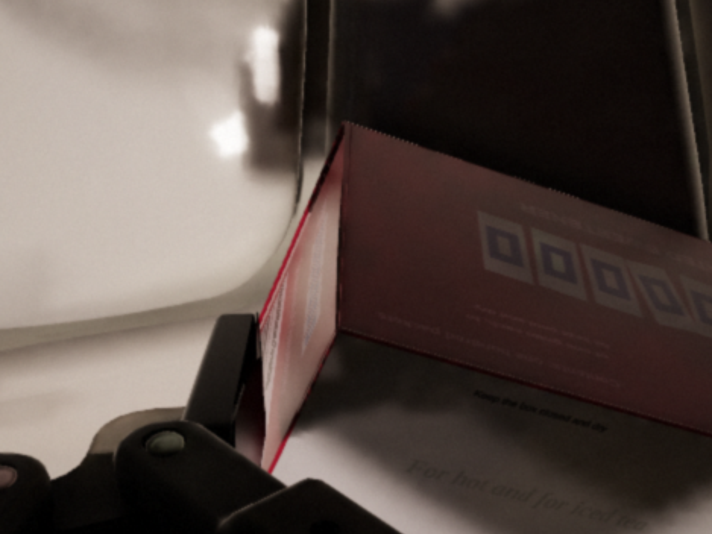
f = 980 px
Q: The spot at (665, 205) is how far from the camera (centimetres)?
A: Its depth is about 21.1 cm.
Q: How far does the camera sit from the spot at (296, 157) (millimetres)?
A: Somewhere near 212 mm.
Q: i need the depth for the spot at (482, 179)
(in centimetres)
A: Maybe 19.5 cm.
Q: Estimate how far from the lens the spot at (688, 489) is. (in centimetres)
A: About 16.1 cm.
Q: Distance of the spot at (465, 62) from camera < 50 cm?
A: Yes
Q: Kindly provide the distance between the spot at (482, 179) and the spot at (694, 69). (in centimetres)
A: Close to 7.4 cm.
